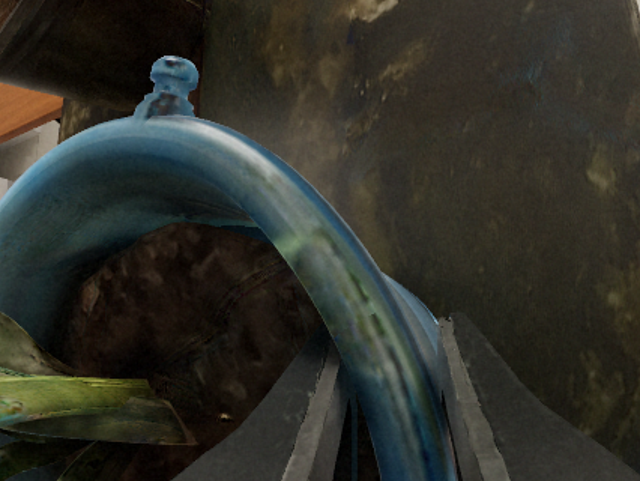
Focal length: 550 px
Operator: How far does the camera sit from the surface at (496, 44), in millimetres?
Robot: about 197 mm
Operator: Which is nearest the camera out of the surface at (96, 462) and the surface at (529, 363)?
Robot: the surface at (96, 462)
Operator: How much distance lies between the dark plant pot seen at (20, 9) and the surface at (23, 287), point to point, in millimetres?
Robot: about 116 mm
